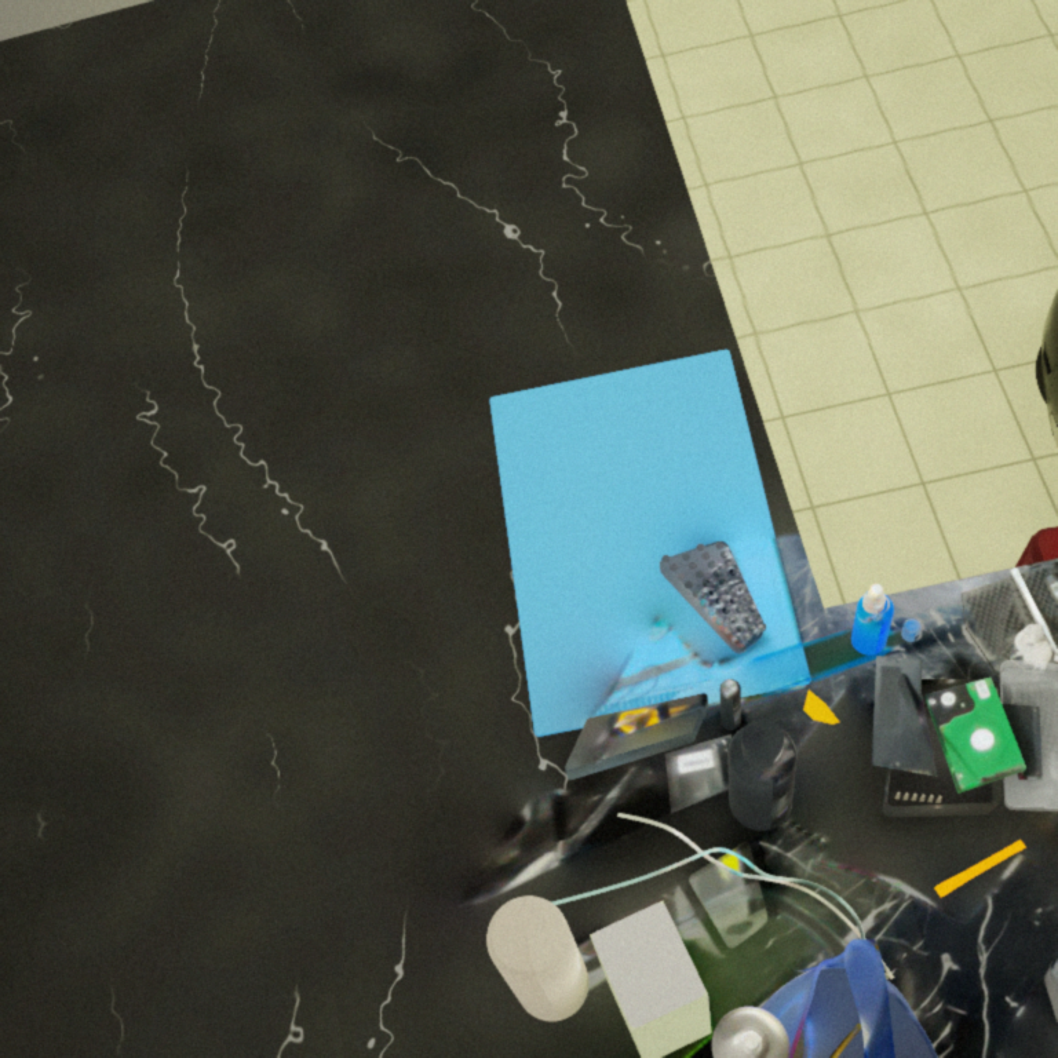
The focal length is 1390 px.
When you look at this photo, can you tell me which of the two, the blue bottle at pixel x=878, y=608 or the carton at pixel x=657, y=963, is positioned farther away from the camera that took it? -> The blue bottle
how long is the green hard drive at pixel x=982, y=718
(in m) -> 0.10 m
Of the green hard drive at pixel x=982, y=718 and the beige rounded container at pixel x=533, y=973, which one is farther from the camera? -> The green hard drive
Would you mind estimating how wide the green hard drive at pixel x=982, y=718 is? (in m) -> 0.07 m
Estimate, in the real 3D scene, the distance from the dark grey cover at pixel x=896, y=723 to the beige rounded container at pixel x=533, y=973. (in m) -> 0.46 m
